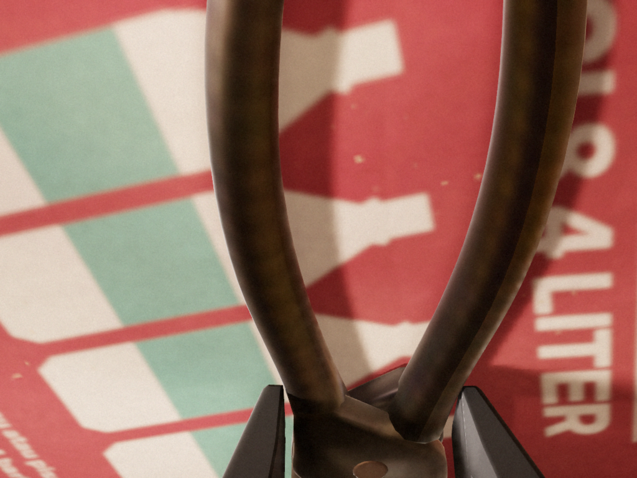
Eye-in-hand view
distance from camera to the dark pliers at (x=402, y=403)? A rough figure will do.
5 inches.

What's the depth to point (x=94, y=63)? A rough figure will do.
4 inches.

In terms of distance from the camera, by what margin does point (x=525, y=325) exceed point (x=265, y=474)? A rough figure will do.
1 inch.

